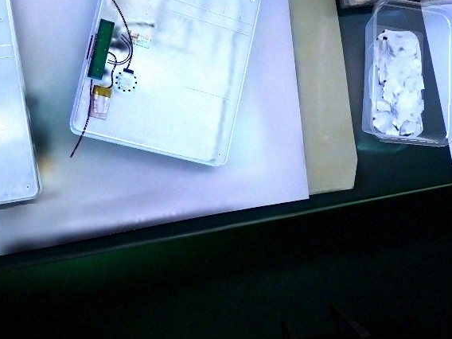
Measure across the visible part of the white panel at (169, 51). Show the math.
Real size ≈ 18.7 cm
Edges: (93, 36), (246, 68)
Apparent size = √((246 - 93)² + (68 - 36)²) = 156 px
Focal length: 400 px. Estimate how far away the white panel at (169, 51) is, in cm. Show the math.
Distance = focal length × real size / apparent size = 400 × 18.7 / 156 = 47.9 cm
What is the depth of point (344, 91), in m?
0.547
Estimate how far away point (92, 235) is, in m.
0.490
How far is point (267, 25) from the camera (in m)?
0.530
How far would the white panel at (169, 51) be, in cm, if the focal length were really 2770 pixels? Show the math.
Distance = focal length × real size / apparent size = 2770 × 18.7 / 156 = 332.0 cm
